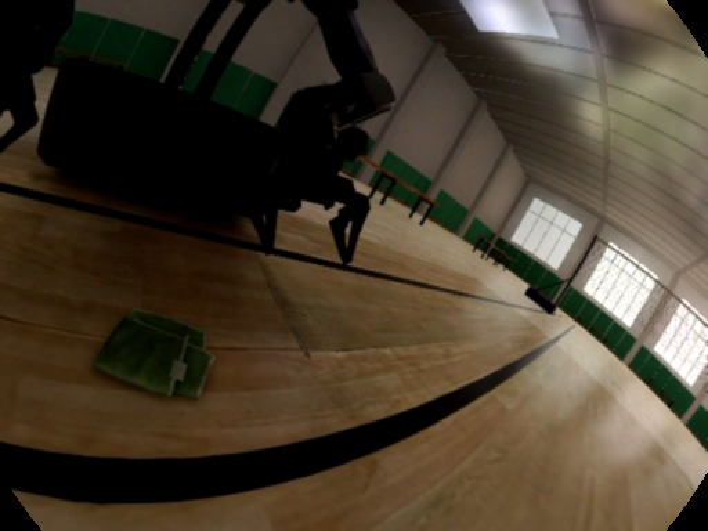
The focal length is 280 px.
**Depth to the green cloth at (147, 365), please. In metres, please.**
0.208 m

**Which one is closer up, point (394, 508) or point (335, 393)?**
Point (394, 508)

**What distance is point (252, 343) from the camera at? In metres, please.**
0.339 m

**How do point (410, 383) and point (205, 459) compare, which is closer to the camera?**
Point (205, 459)

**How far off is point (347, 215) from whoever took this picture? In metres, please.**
0.357 m

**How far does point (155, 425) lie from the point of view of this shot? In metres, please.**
0.173 m

